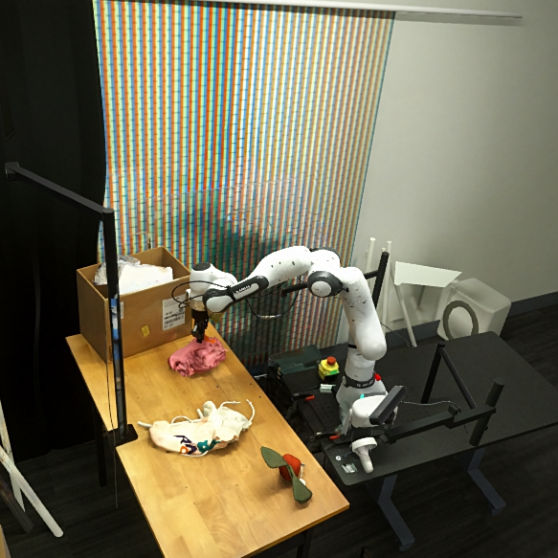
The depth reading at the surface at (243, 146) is 2.74m.
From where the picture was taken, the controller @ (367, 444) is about 2.11m away.
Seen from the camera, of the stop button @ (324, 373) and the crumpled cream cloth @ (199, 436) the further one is the stop button.
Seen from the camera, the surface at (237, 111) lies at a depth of 2.64m.
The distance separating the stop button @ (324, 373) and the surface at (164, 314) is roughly 0.73m.
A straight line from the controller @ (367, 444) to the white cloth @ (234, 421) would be 0.48m long.
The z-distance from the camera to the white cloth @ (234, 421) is 2.08m.
